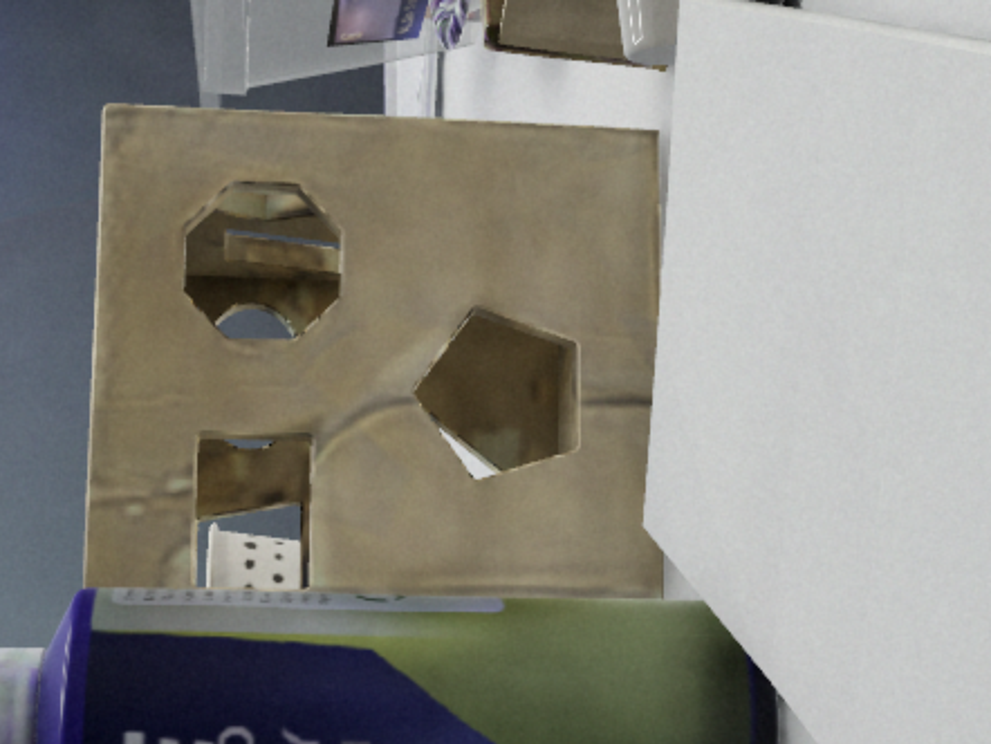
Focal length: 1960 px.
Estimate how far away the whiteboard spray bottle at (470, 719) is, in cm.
36.9
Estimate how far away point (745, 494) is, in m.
0.36
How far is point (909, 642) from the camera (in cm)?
28.1
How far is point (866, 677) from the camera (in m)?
0.30
